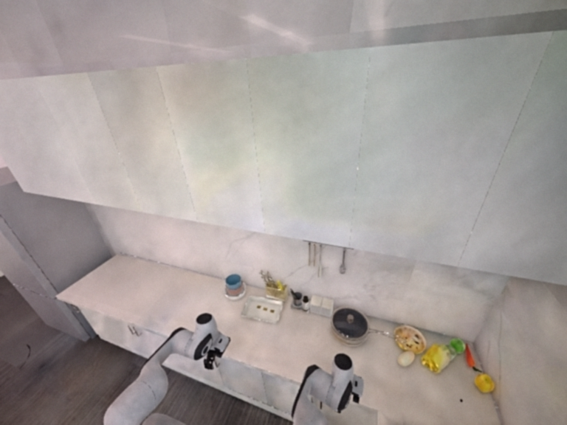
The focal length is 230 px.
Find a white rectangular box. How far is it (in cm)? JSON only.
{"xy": [320, 303], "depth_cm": 178.1}
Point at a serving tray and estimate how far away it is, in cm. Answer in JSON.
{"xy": [275, 307], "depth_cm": 189.3}
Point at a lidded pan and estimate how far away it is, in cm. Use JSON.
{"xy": [348, 317], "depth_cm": 162.5}
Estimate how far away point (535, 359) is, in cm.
105.2
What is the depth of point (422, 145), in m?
0.783
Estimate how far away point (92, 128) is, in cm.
127.5
